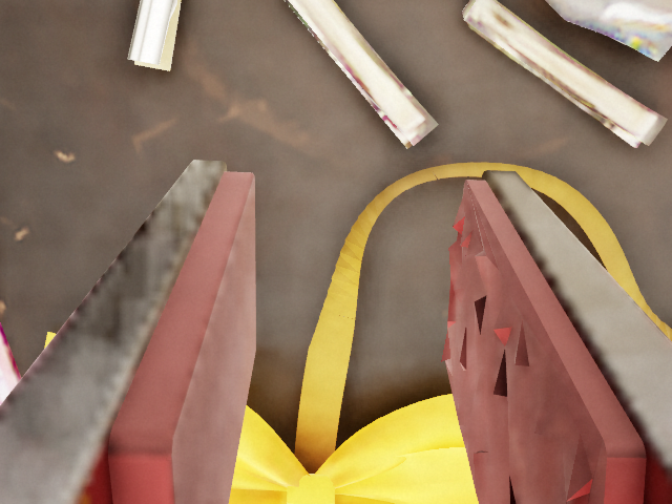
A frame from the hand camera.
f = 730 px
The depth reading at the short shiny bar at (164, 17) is fourteen centimetres.
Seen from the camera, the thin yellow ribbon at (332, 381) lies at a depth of fifteen centimetres.
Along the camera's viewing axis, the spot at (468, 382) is seven centimetres out.
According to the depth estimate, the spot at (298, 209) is fifteen centimetres from the camera.
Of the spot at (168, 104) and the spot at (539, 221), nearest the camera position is the spot at (539, 221).
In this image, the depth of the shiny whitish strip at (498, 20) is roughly fifteen centimetres.
